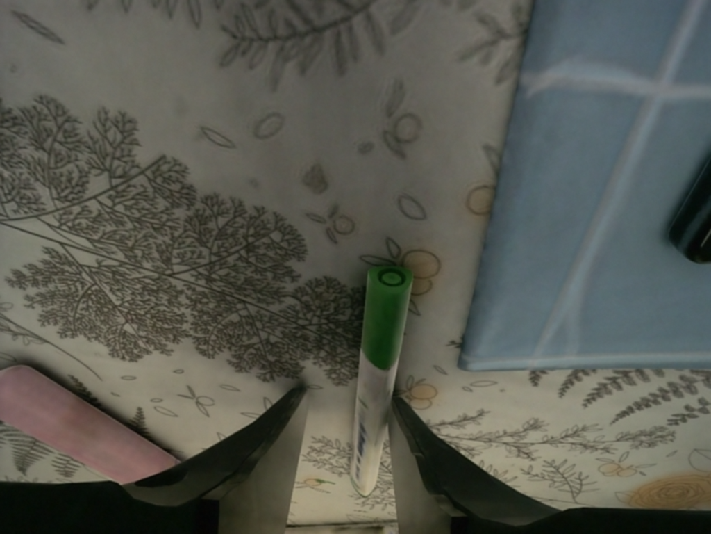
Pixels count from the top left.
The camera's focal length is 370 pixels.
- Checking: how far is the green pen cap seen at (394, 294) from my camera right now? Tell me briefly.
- 9.3 centimeters or so.
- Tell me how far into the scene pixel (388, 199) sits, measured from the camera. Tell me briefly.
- Roughly 9.1 centimeters from the viewpoint.
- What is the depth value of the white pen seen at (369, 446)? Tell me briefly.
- Roughly 14.0 centimeters from the viewpoint.
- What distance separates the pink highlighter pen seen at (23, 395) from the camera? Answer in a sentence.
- I'd say 12.8 centimeters.
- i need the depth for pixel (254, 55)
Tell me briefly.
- Estimated at 7.3 centimeters.
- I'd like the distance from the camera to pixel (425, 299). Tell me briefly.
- Roughly 11.1 centimeters from the viewpoint.
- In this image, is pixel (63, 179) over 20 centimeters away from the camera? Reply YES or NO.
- NO
